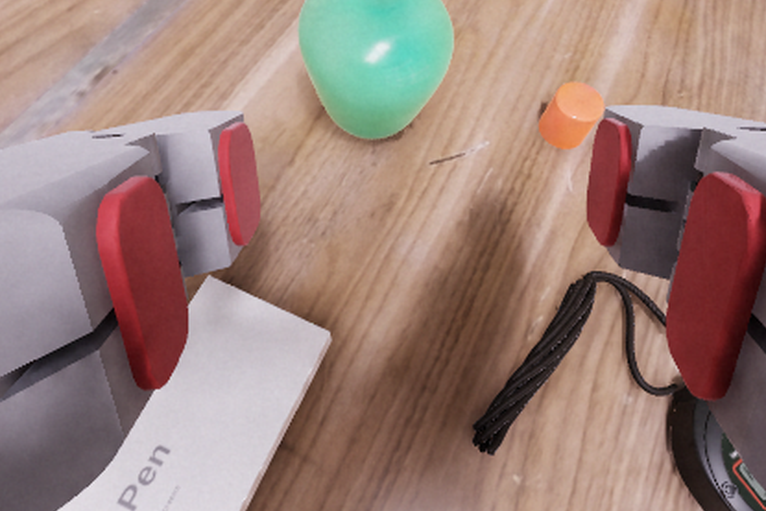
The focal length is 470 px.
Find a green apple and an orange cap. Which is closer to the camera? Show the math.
Green apple: pixel (362, 85), depth: about 19.5 cm
Orange cap: pixel (576, 111), depth: about 24.4 cm
Comparison: 19.5 < 24.4
Closer: green apple
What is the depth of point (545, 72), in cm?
28.7
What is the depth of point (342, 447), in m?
0.191
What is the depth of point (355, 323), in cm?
21.2
